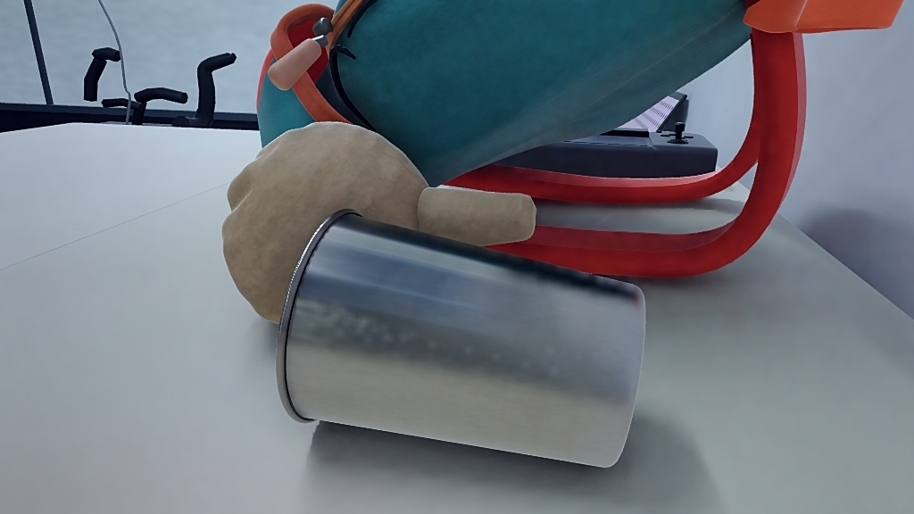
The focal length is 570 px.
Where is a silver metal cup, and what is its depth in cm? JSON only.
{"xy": [393, 335], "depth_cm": 13.1}
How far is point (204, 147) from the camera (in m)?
0.61
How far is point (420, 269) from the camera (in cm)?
13.8
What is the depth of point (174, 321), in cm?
22.3
